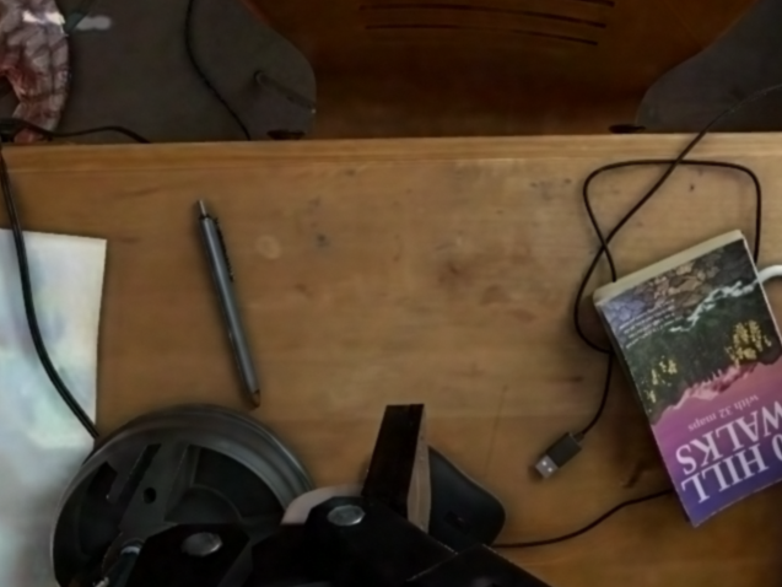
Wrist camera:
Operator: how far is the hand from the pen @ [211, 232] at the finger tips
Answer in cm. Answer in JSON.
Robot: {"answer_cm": 43.1}
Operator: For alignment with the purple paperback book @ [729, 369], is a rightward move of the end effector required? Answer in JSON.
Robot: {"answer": true}
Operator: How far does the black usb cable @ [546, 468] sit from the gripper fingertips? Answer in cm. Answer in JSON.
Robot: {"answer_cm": 41.4}
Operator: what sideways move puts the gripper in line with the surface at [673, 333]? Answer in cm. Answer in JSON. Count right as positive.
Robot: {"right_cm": 9.7}
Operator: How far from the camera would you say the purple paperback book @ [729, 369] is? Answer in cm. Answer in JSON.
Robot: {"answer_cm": 55.4}
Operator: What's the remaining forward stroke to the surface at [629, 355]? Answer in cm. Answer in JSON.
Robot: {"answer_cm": 35.1}
